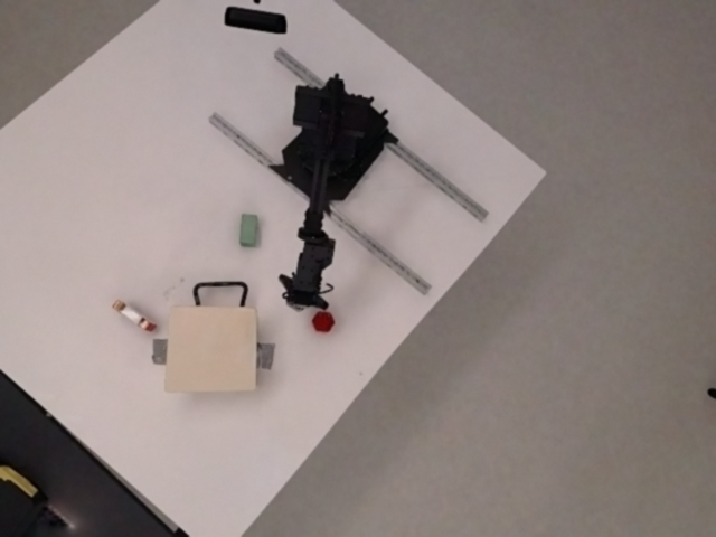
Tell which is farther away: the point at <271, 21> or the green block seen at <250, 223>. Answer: the green block seen at <250, 223>
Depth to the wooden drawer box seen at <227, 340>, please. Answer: 956 mm
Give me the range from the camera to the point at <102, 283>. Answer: 1053 mm
